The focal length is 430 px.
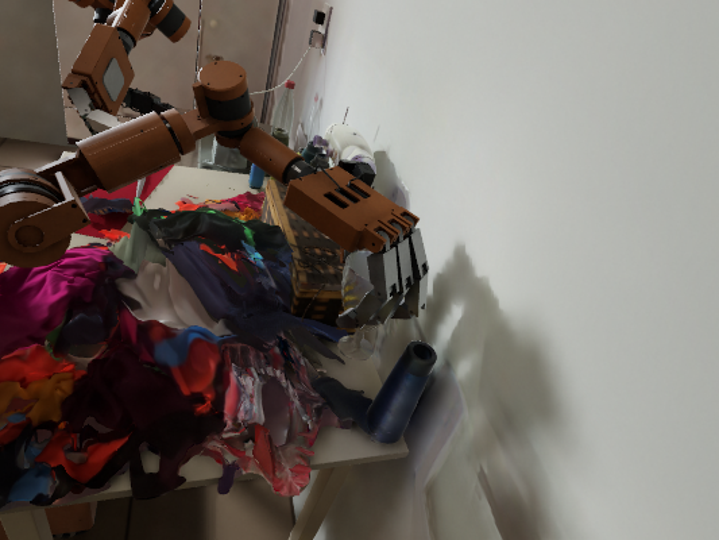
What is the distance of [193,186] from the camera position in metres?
1.19

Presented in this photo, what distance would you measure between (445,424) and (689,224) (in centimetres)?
42.3

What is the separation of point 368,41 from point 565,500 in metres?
0.99

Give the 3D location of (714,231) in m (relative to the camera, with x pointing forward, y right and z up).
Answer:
(0.345, 0.276, 0.030)

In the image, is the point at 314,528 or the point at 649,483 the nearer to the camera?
the point at 649,483

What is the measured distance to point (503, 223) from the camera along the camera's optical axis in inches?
22.21

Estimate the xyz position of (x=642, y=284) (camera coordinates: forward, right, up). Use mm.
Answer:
(394, 253, -13)

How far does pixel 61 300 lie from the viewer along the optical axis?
2.283 feet

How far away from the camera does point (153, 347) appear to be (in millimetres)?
677

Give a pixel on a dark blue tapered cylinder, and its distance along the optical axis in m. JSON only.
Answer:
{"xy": [387, 405], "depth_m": 0.677}

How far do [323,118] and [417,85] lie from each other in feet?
2.00

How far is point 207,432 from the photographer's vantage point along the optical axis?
62.0cm

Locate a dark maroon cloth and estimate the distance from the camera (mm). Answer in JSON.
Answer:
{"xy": [82, 451], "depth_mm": 569}

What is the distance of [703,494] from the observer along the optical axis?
1.119 ft

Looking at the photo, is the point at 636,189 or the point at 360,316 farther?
the point at 360,316

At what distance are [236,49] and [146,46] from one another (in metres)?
0.42

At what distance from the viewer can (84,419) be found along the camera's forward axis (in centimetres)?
57.5

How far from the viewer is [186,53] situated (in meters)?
2.08

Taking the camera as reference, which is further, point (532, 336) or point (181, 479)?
point (181, 479)
